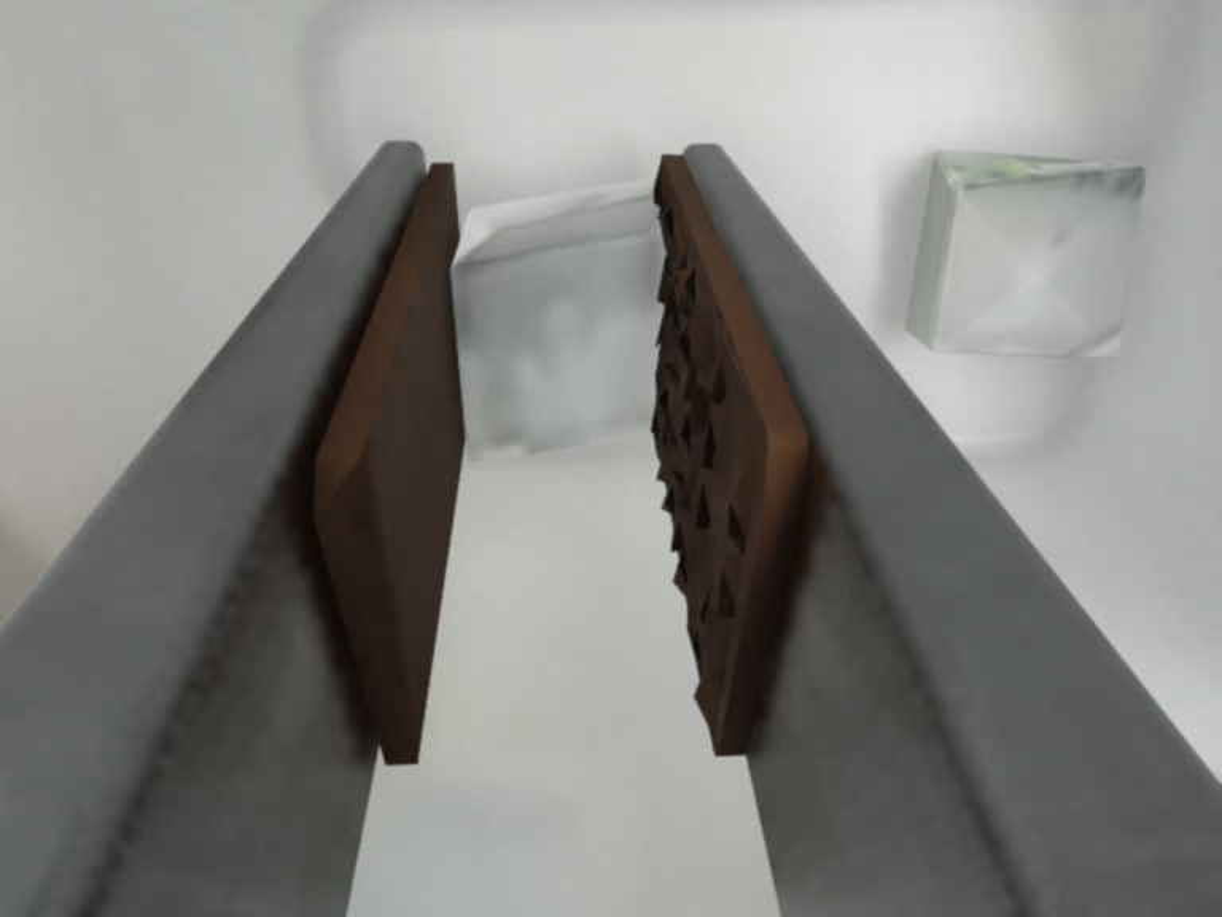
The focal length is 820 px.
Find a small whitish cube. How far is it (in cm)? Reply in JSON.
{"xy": [579, 317], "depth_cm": 7.4}
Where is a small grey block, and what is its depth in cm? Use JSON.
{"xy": [1019, 277], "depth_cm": 9.5}
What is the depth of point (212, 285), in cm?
7.7
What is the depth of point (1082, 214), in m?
0.092
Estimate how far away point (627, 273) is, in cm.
7.2
